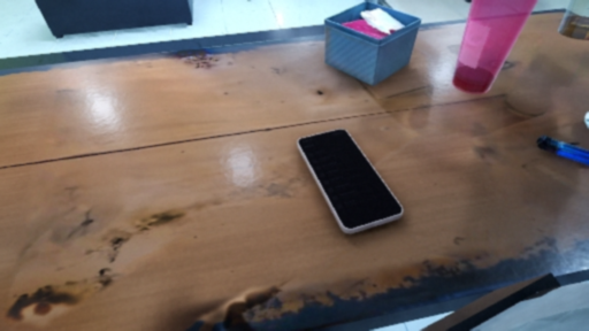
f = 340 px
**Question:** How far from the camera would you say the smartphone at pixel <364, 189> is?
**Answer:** 16.0 inches

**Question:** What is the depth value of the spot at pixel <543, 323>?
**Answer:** 3.7 inches

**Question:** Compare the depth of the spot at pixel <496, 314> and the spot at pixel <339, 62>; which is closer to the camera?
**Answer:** the spot at pixel <496, 314>

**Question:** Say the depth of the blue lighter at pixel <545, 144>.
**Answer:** 18.0 inches

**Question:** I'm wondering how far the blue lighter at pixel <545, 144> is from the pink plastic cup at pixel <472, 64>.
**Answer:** 6.2 inches

